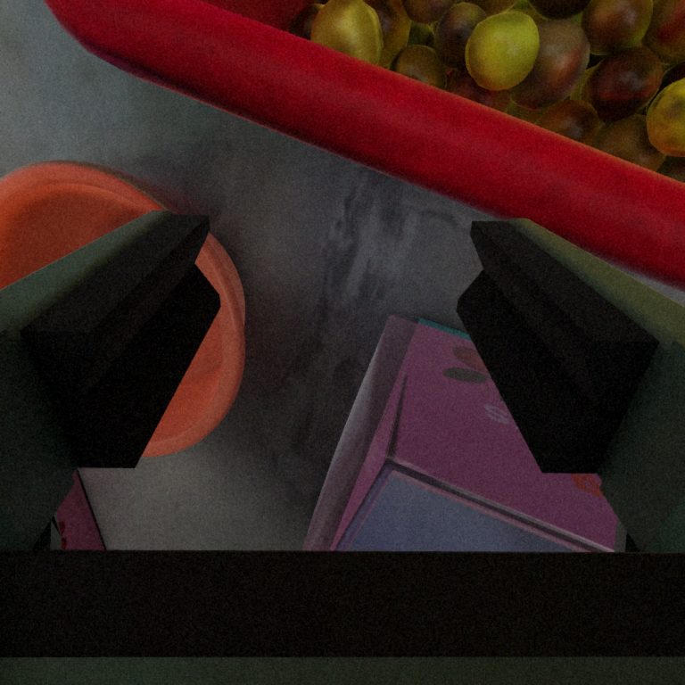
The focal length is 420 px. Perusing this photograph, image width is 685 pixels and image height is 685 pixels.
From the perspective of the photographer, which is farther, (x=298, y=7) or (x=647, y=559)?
(x=298, y=7)

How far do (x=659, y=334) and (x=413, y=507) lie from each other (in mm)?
446

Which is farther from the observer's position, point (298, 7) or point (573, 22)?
point (298, 7)

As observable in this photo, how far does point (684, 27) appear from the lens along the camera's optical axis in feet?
0.616

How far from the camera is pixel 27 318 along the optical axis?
0.047 metres

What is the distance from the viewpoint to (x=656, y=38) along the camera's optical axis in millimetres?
197

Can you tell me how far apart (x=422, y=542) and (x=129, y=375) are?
0.417 meters

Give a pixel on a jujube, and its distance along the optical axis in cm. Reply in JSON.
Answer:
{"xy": [516, 36], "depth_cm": 17.9}

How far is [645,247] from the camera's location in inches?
4.43

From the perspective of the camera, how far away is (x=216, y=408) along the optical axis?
384 millimetres

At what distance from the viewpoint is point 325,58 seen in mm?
116

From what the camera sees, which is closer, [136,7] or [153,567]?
[153,567]

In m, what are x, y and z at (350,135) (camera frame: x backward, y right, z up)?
(-0.119, 0.002, 0.059)

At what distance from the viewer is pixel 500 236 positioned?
3.13 inches

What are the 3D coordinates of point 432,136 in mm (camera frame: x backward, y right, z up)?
(-113, 24, 56)

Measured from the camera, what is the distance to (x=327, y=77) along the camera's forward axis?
11.5cm
